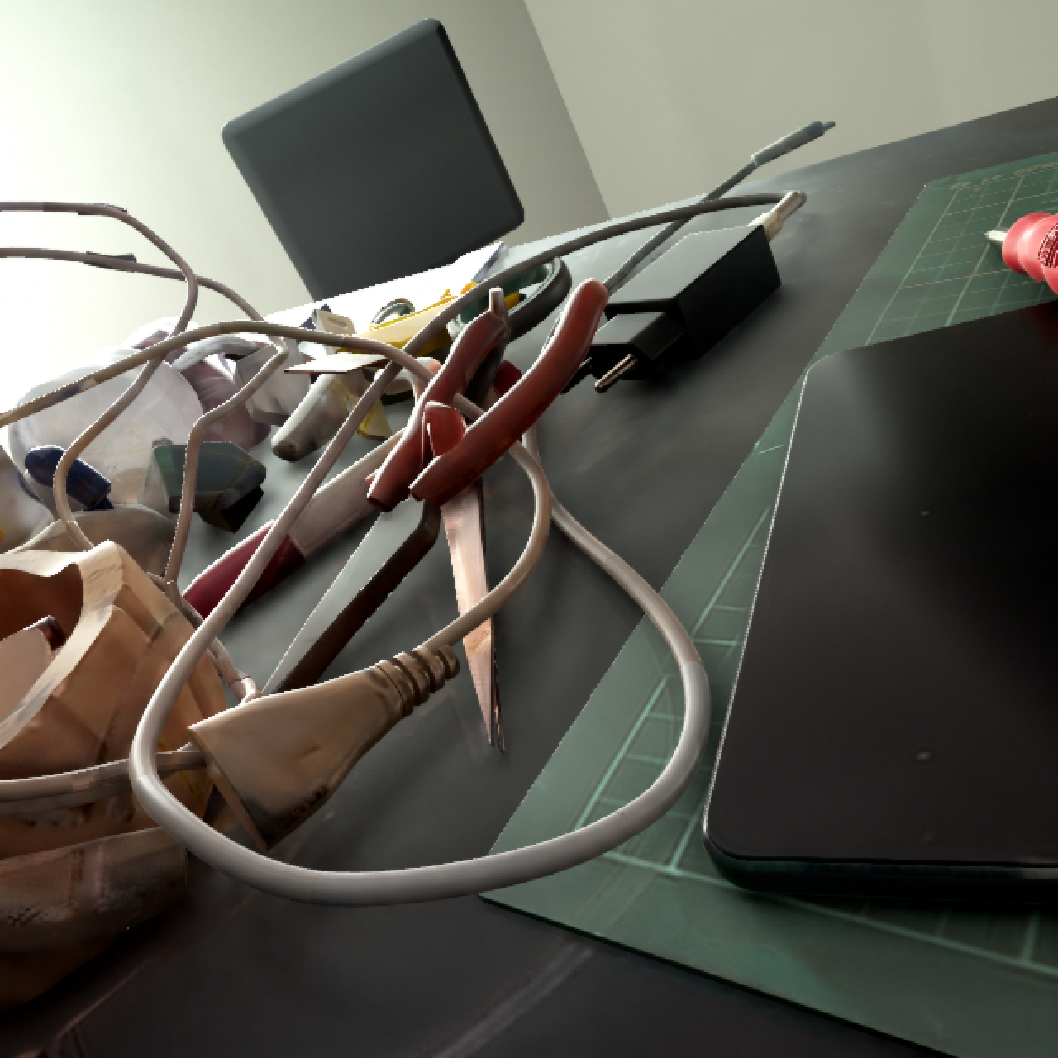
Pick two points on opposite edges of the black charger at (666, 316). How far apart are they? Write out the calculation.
Actual span ≈ 7.4 cm
Endpoints: (593, 376), (766, 237)
Span in the image = √((766 − 593)² + (376 − 237)²) = 222 px
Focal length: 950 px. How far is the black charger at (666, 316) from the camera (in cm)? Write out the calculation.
Depth = focal length × actual span / span in the image = 950 × 7.4 / 222 = 31.7 cm
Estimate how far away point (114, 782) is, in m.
0.170
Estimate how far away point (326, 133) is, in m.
1.433
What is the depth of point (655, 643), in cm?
19.5
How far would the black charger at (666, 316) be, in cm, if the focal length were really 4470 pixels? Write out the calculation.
Depth = focal length × actual span / span in the image = 4470 × 7.4 / 222 = 149.0 cm
